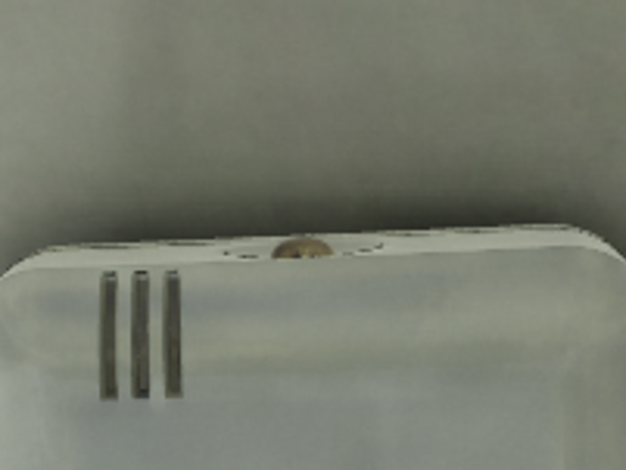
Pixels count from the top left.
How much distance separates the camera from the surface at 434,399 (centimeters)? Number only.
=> 11.9
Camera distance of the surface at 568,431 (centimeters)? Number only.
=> 11.9
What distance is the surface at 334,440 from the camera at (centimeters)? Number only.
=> 11.9
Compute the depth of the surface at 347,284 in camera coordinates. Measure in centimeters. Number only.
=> 12.1
